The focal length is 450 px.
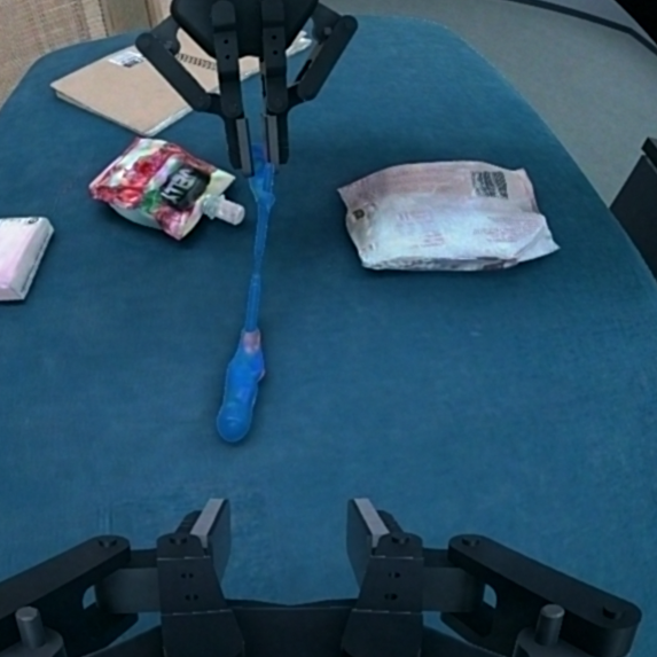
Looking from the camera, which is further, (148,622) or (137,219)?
(137,219)

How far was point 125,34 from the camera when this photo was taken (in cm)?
55.9

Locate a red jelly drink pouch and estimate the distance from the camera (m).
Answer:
[141,190], 0.325 m

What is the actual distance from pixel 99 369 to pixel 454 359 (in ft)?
0.781

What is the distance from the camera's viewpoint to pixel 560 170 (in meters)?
0.433

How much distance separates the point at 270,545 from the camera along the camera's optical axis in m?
0.226

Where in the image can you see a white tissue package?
(484, 224)

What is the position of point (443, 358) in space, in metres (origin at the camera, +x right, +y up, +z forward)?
(0.077, -0.020, 0.297)

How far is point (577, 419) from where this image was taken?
0.922ft

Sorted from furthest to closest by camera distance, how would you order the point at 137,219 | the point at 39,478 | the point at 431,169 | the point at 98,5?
the point at 98,5
the point at 431,169
the point at 137,219
the point at 39,478

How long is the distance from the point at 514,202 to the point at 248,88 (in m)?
0.318

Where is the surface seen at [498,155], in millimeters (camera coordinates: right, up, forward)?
(182, 181, 431)

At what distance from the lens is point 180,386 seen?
27.0 centimetres

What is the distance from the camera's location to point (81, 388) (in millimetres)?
262

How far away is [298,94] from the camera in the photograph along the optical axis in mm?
235

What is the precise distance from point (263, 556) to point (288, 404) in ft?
0.305

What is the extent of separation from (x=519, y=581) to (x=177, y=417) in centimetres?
22.2

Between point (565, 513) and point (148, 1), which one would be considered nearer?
point (565, 513)

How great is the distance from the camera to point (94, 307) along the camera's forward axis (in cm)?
29.4
